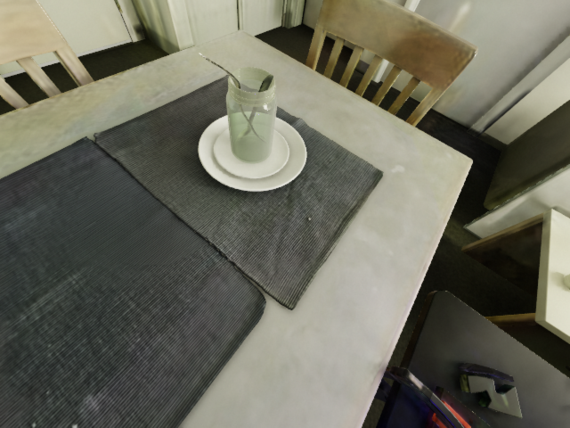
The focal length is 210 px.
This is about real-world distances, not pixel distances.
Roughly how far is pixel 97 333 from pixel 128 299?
1.72 inches

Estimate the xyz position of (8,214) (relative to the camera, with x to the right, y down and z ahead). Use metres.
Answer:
(-0.393, 0.001, 0.304)

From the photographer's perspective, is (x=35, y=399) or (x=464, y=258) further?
(x=464, y=258)

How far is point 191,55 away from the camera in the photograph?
0.559 meters

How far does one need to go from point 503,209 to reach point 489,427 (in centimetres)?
133.8

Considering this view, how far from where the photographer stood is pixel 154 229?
0.321 metres

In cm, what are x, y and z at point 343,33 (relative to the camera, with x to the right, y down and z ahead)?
(17.0, -52.4, 62.2)

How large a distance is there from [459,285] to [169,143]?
4.871 feet

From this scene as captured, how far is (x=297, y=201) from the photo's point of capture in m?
0.379

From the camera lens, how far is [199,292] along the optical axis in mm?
288

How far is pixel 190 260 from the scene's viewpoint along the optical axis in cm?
30.6

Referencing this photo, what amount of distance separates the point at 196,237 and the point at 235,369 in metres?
0.182

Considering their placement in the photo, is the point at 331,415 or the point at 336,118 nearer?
the point at 331,415

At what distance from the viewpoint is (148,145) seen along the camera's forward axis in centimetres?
39.5

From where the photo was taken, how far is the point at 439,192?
44.0 cm

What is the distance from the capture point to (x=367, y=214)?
389 millimetres

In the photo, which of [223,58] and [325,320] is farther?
[223,58]
